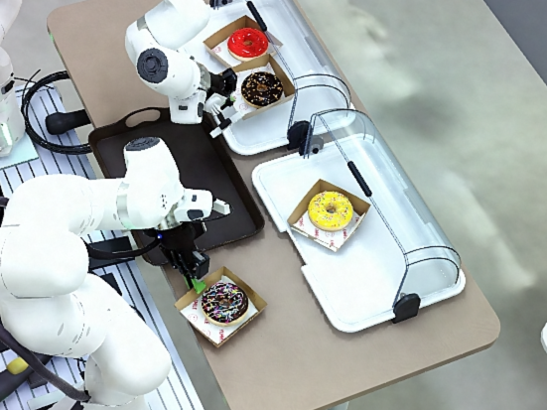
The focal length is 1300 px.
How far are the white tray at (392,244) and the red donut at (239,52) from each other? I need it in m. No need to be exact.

I get 0.6m.

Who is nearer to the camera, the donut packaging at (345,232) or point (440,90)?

The donut packaging at (345,232) is closer to the camera.

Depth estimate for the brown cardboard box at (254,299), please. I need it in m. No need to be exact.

2.6m.

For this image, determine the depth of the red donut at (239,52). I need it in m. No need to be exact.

Close to 3.0m.

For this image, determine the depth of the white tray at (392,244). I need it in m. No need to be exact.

Roughly 2.8m from the viewpoint.

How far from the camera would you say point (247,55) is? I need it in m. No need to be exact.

Roughly 3.0m.

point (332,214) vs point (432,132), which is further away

The farther one is point (432,132).

